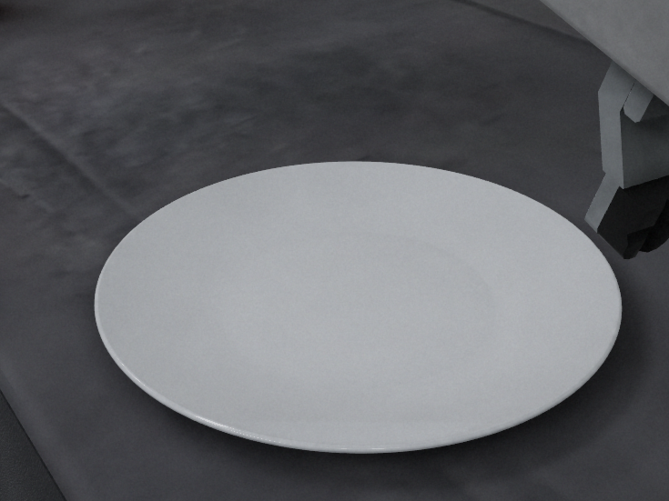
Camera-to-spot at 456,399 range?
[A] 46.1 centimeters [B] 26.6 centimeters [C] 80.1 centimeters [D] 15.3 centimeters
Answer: B
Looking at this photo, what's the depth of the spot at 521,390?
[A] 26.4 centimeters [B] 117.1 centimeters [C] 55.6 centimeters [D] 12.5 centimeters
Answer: A
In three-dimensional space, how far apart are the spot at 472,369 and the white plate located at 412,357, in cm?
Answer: 2.0 centimeters
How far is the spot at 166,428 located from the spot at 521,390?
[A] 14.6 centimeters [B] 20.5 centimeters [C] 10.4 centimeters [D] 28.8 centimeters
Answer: C
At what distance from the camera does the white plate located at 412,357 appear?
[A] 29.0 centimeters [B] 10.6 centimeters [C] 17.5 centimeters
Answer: A
